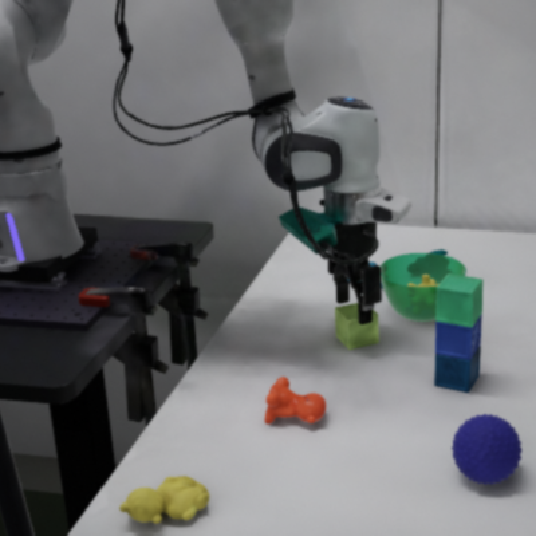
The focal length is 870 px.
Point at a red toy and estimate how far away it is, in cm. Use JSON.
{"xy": [284, 399], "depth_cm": 120.3}
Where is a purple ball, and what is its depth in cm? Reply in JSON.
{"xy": [483, 457], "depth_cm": 104.6}
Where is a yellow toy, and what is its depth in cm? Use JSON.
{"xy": [185, 489], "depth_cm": 103.3}
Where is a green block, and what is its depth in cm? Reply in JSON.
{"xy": [465, 310], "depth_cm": 123.1}
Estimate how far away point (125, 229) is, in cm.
158.8
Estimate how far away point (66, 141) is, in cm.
200.5
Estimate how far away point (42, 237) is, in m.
1.314
